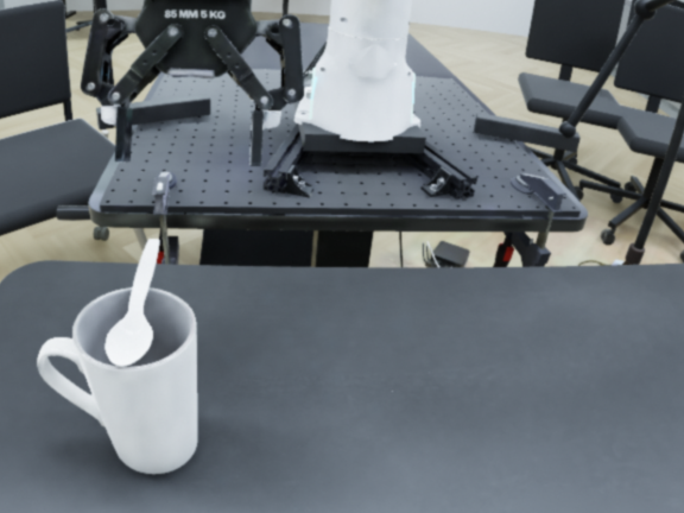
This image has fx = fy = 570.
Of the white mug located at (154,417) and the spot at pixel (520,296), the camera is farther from the spot at pixel (520,296).
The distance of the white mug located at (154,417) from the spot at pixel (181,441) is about 4.5 cm.
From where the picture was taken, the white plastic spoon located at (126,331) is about 36.6 cm away.
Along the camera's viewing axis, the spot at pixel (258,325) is 56.5 cm out.
